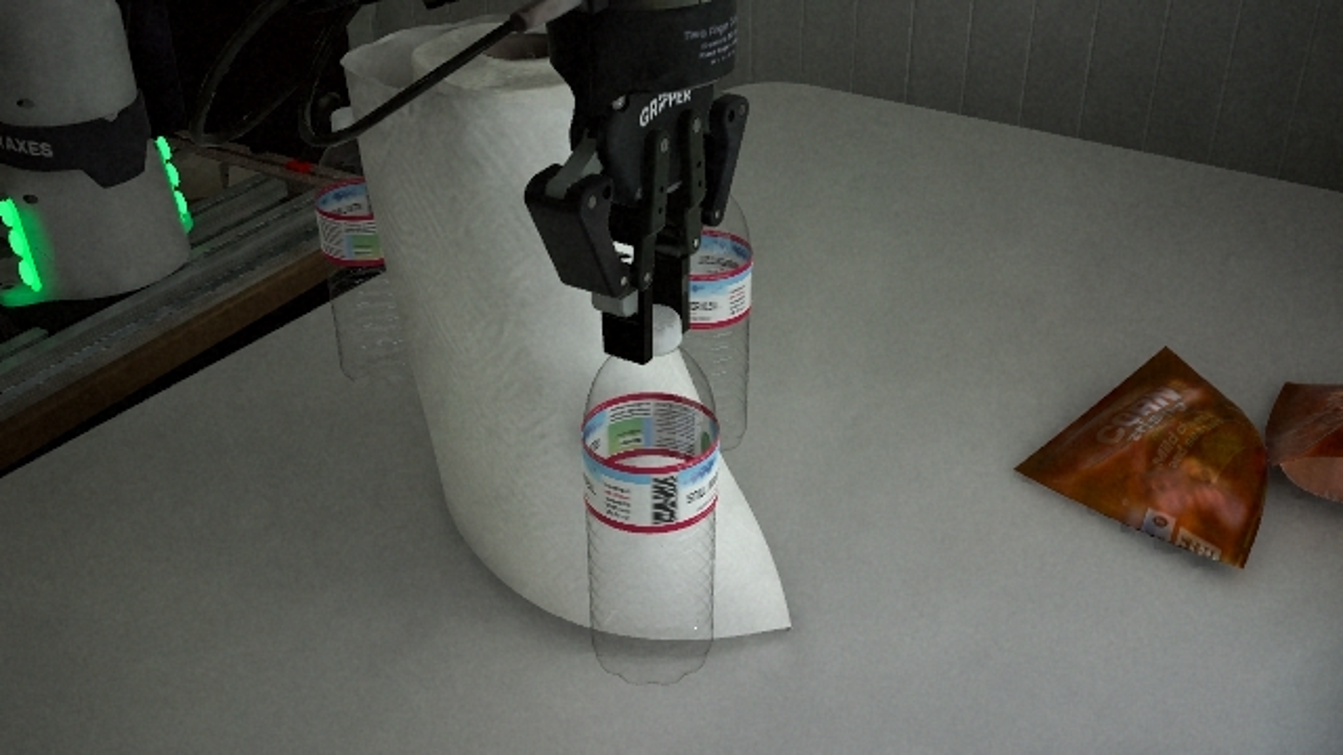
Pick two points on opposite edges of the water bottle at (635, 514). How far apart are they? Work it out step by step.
True size ≈ 6.1 cm
Edges: (585, 514), (715, 514)
Apparent size = 715 − 585 = 130 px
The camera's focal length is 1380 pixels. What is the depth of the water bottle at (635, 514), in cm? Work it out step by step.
Distance = focal length × true size / apparent size = 1380 × 6.1 / 130 = 64.8 cm
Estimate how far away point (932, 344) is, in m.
1.026
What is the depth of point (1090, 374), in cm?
98.8
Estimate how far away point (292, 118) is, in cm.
136.7
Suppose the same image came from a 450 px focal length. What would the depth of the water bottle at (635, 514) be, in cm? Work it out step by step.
Distance = focal length × true size / apparent size = 450 × 6.1 / 130 = 21.1 cm
